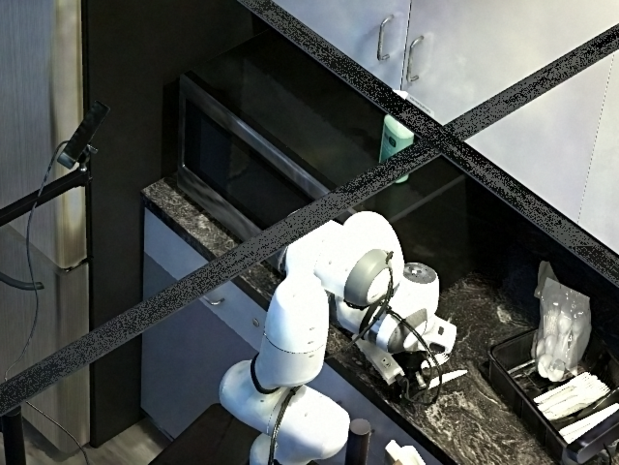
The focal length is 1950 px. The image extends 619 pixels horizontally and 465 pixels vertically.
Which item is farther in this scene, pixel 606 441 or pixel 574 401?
pixel 574 401

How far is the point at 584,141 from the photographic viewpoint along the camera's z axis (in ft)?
11.75

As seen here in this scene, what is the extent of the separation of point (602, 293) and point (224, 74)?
3.089ft

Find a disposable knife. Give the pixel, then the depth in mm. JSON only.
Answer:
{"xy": [592, 419], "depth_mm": 3915}

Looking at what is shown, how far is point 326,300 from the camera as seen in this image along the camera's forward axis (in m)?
3.34

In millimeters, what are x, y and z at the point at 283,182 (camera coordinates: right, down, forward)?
(-53, -102, 4007)

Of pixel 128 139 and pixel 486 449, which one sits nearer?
pixel 486 449

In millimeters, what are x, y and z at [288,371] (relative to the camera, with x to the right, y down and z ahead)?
(-36, 241, 3381)

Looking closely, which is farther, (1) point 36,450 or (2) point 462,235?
(1) point 36,450

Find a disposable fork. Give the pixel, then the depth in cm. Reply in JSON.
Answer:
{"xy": [589, 392], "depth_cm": 394.4}

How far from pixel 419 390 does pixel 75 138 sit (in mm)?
839

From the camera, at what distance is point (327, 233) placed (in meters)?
3.33

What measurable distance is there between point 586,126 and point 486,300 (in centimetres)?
72.2

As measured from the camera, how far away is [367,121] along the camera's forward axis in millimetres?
4049

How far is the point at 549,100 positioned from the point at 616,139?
0.530 feet

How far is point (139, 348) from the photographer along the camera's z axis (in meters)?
4.73

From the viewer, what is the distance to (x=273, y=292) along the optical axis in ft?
13.65

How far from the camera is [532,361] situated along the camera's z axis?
4.05 meters

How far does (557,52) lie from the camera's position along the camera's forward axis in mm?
3529
